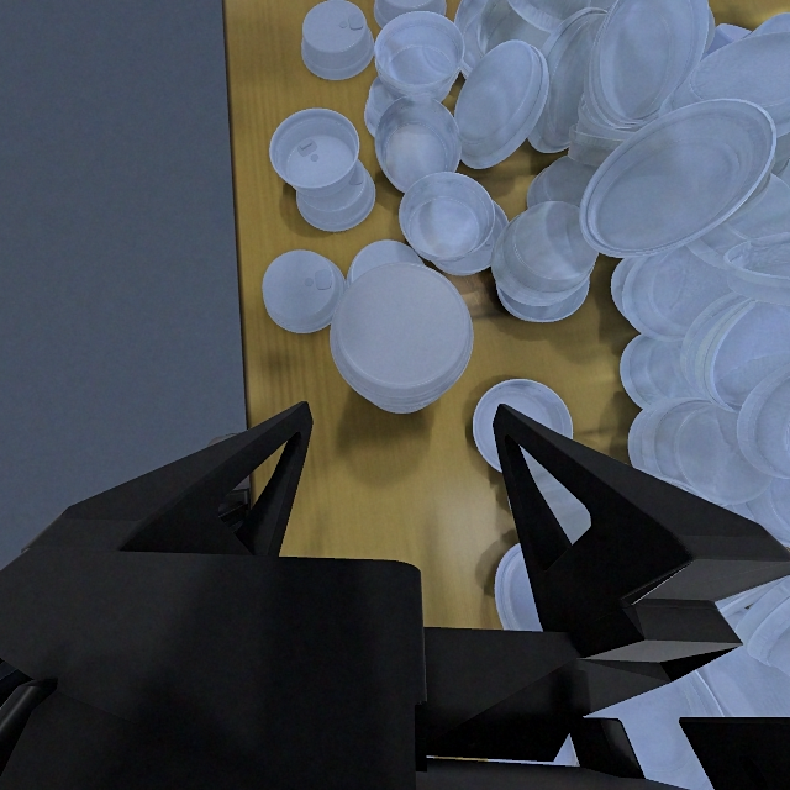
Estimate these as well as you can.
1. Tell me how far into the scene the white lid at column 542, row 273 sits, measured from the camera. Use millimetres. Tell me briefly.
I'd estimate 197 mm.
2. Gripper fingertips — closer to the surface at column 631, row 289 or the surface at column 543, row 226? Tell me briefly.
Looks like the surface at column 543, row 226.
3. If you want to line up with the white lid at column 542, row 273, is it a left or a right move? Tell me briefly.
The answer is right.
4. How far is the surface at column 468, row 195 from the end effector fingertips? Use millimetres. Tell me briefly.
approx 232 mm
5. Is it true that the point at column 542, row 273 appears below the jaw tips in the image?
No.
